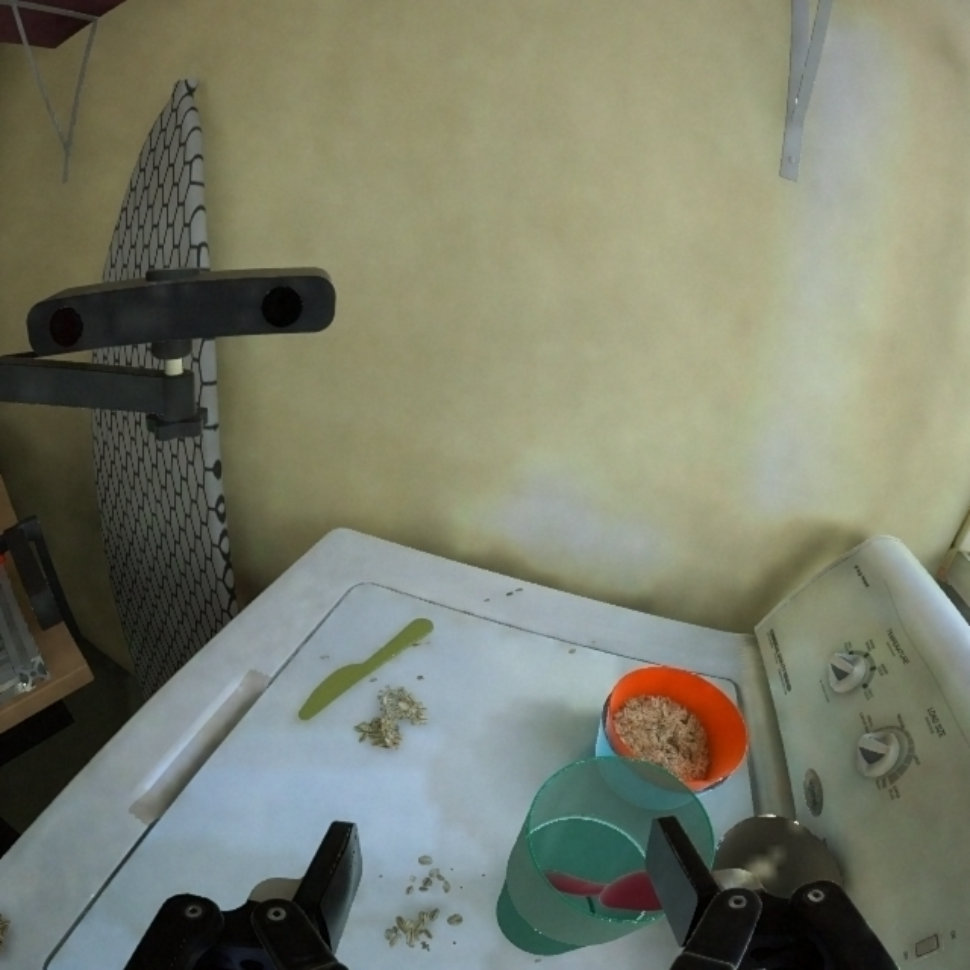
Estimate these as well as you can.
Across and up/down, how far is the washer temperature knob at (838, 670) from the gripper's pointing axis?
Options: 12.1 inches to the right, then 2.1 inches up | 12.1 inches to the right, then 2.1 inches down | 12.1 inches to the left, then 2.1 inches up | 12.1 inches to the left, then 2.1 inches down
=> 12.1 inches to the right, then 2.1 inches down
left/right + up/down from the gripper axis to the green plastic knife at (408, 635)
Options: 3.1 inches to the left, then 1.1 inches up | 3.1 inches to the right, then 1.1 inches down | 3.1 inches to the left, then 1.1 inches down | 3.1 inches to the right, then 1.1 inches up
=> 3.1 inches to the left, then 1.1 inches down
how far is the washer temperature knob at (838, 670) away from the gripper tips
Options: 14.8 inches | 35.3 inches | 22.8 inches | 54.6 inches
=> 14.8 inches
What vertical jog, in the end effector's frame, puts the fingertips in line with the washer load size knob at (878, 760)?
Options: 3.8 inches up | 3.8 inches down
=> 3.8 inches down
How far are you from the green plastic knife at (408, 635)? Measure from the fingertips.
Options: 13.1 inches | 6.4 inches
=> 13.1 inches
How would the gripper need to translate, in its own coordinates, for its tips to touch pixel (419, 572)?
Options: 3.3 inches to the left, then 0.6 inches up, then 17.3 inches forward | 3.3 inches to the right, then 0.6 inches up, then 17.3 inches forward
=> 3.3 inches to the left, then 0.6 inches up, then 17.3 inches forward
